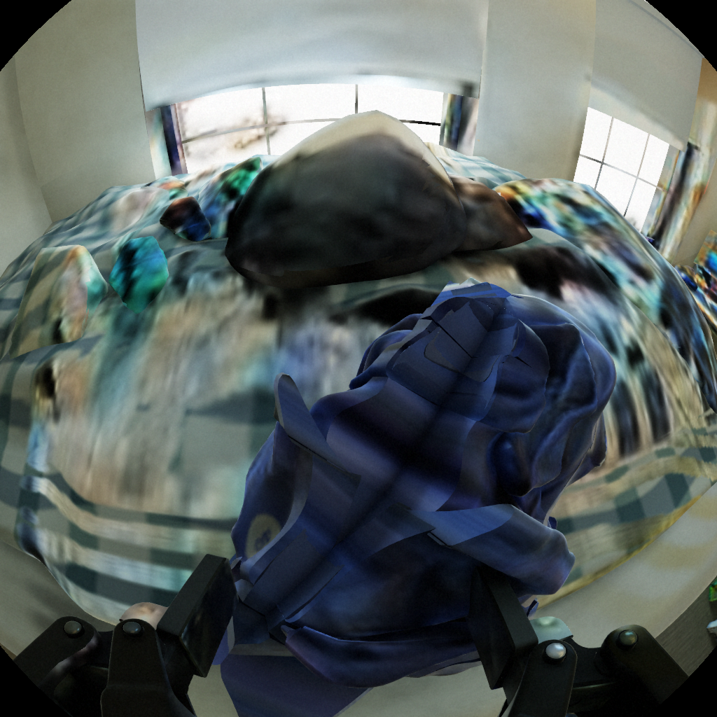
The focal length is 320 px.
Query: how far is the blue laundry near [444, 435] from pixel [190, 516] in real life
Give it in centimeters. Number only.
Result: 20.7
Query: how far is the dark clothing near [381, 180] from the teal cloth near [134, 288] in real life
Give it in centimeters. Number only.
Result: 37.3
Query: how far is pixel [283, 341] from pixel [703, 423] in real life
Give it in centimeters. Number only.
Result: 57.2
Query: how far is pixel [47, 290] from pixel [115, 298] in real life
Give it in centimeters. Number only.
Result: 15.0
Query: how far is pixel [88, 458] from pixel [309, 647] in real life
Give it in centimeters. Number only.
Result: 28.2
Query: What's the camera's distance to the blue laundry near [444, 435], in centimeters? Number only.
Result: 10.9
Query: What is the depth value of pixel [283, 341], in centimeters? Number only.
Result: 33.1
